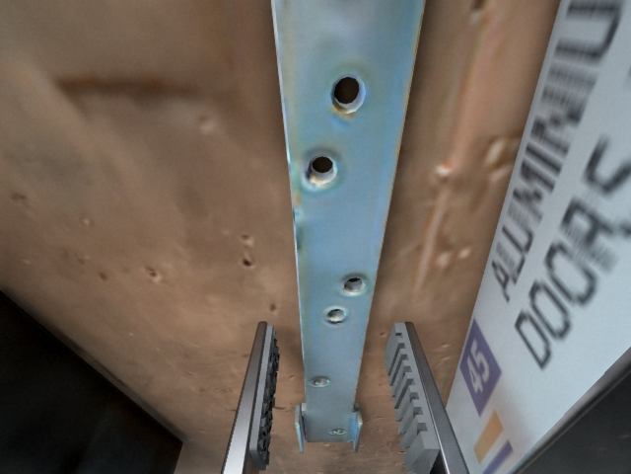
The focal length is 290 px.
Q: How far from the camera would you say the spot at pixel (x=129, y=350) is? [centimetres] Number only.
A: 12.9
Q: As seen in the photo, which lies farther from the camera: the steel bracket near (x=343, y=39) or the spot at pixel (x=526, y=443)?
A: spot at pixel (x=526, y=443)
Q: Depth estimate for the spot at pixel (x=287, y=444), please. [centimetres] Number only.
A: 21.4
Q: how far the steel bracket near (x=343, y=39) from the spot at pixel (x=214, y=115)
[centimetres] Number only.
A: 3.2
